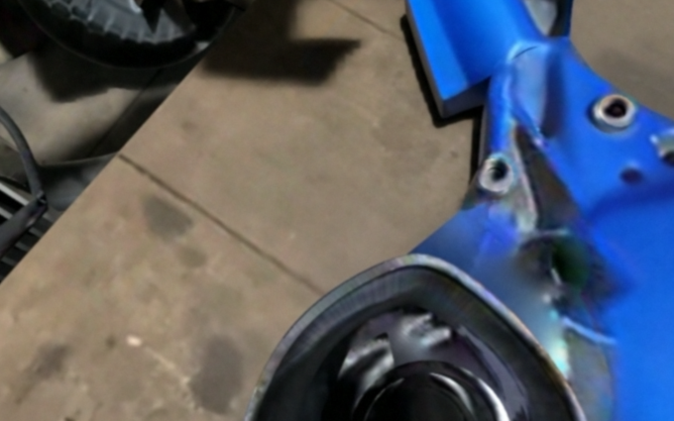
**Estimate, in the real 3D scene, the distance from pixel (95, 53) to pixel (623, 302).
[a] 12.1in
[b] 19.0in**
[b] 19.0in

**Tell me how far it is between pixel (627, 2) and pixel (388, 23).
[a] 3.3in
[b] 5.1in**
[b] 5.1in

**What's the range from the camera to pixel (623, 302)?
[a] 5.0in
[b] 2.6in**
[a] 5.0in

**What's the length of the vector from pixel (460, 19) to pixel (330, 60)?
[a] 0.9in
[b] 1.6in
[c] 2.9in**
[c] 2.9in

